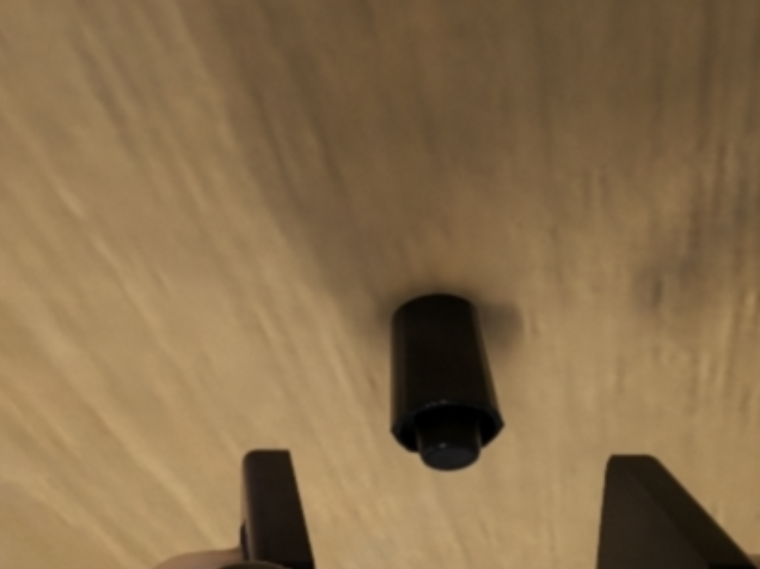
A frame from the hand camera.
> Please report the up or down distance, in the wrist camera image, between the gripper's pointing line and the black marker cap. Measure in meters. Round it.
up 0.01
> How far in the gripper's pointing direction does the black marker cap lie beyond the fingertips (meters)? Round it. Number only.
0.02
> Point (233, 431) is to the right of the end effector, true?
nope
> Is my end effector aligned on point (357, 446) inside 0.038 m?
yep
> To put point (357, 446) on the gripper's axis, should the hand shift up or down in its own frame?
down
